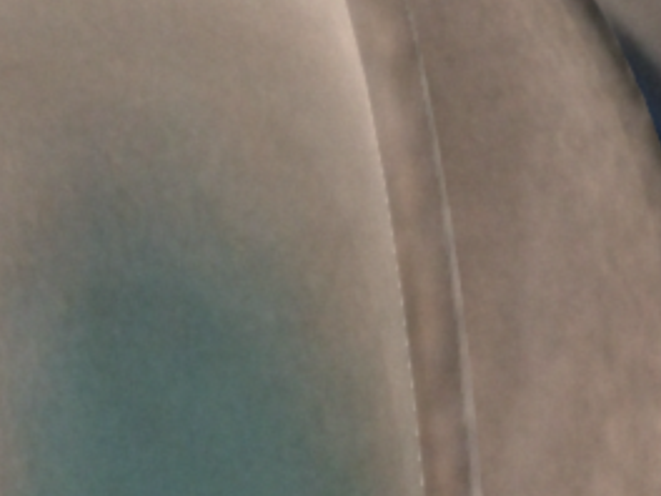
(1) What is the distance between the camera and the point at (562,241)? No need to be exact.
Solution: 27 cm
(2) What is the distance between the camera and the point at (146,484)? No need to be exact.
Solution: 21 cm
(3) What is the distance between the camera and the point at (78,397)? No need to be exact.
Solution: 22 cm
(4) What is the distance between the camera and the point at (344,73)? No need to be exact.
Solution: 16 cm
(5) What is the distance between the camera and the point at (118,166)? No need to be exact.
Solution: 21 cm
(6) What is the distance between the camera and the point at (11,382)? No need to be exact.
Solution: 23 cm
